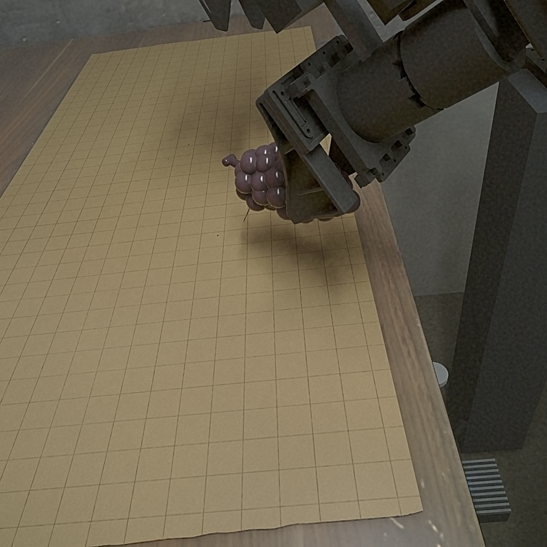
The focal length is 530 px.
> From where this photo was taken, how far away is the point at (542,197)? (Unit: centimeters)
78.2 centimetres
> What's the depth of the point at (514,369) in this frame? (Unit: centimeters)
105.4 centimetres
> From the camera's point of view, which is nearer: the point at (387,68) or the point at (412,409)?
The point at (387,68)
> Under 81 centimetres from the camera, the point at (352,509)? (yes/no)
Yes
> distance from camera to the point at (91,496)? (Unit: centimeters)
36.9 centimetres
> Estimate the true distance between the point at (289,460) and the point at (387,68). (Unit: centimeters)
26.6 centimetres
